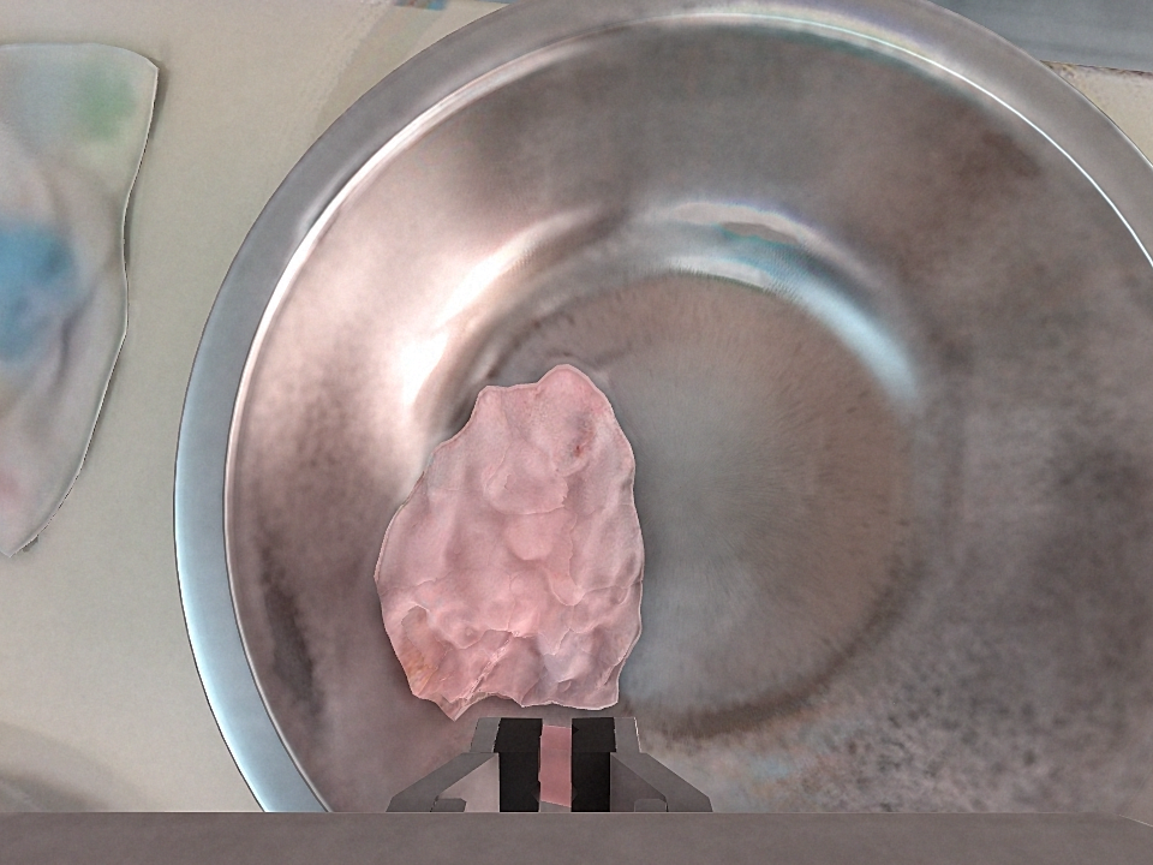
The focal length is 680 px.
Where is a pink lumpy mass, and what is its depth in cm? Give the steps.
Position in the image: (539, 477)
Opposite edges: (499, 465), (566, 497)
Apparent size = sqrt((566 - 499)**2 + (497 - 465)**2) = 74 px
True size ~ 2.6 cm
Depth = focal length * true size / apparent size = 680 * 2.6 / 74 = 23.9 cm
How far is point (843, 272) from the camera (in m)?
0.246
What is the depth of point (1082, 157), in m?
0.180
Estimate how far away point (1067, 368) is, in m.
0.207
